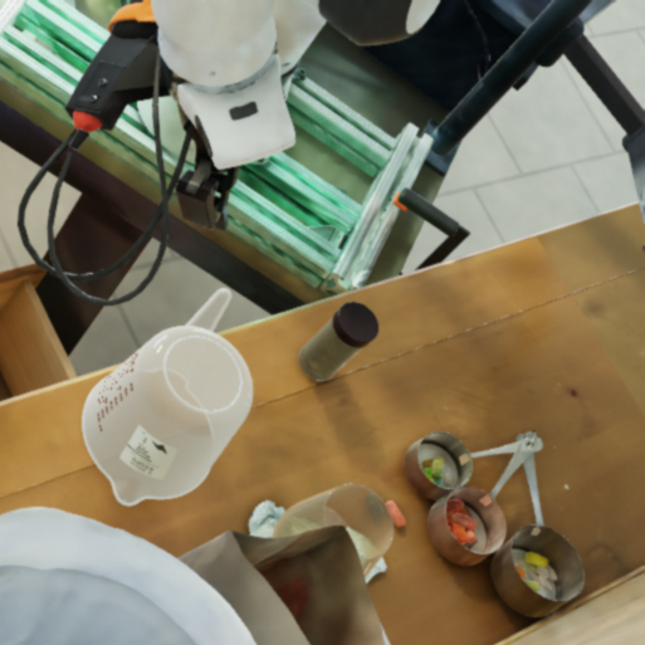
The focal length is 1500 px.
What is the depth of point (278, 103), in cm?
110.5
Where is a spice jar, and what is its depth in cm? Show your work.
Position in the image: (325, 356)
Opposite edges: (311, 338), (341, 368)
Apparent span = √((341 − 311)² + (368 − 338)²) = 42 px
Real span ≈ 4.1 cm
Depth = focal length × real span ÷ apparent span = 1500 × 4.1 ÷ 42 = 146.4 cm
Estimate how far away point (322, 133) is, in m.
1.75
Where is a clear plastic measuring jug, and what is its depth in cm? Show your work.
Position in the image: (136, 409)
Opposite edges: (98, 467), (245, 361)
Apparent span = √((245 − 98)² + (467 − 361)²) = 181 px
Real span ≈ 16.3 cm
Depth = focal length × real span ÷ apparent span = 1500 × 16.3 ÷ 181 = 135.1 cm
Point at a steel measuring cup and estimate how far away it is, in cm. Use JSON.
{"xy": [490, 518], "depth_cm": 148.5}
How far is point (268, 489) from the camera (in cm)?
140.1
